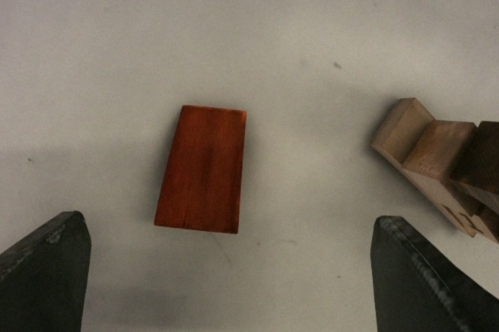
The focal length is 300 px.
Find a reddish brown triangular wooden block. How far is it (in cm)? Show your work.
Pixel: (207, 194)
Opposite edges: (166, 165), (241, 172)
Span in the image = sqrt((241 - 166)**2 + (172 - 165)**2) = 75 px
Physical span ~ 2.9 cm
Depth = focal length * physical span / span in the image = 300 * 2.9 / 75 = 11.6 cm
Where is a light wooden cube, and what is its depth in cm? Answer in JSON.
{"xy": [437, 166], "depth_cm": 10.8}
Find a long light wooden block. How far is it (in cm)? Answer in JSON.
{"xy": [414, 114], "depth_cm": 12.8}
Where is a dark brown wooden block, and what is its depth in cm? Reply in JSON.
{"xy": [481, 159], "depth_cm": 9.0}
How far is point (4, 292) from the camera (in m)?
0.038
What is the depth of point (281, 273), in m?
0.153
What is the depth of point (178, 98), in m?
0.129
